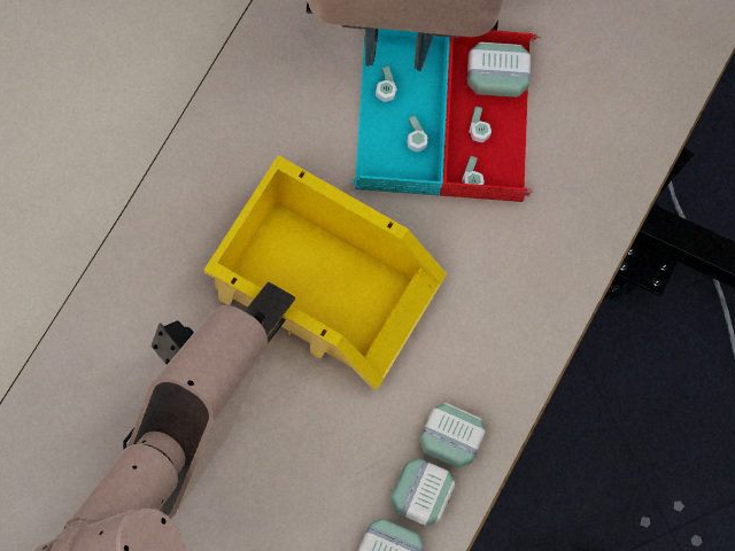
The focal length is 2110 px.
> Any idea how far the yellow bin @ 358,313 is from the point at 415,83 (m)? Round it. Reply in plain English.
A string stretched from the yellow bin @ 358,313 to the point at 415,83 would measure 0.2 m.
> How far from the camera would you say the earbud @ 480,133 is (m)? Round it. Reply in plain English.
The range from the camera to the earbud @ 480,133 is 1.8 m.
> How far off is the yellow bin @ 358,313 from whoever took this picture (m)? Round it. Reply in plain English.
The camera depth at the yellow bin @ 358,313 is 1.8 m.
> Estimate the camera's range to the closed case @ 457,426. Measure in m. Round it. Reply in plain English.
The distance between the camera and the closed case @ 457,426 comes out to 1.7 m.
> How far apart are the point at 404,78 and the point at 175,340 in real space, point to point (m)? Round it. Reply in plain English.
The vector from the point at 404,78 to the point at 175,340 has a length of 0.4 m.
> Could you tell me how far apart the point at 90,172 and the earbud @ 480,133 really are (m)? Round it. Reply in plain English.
Measured point to point, the point at 90,172 and the earbud @ 480,133 are 0.3 m apart.
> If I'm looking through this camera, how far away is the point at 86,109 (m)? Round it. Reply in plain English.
Along the camera's viewing axis, the point at 86,109 is 1.8 m out.
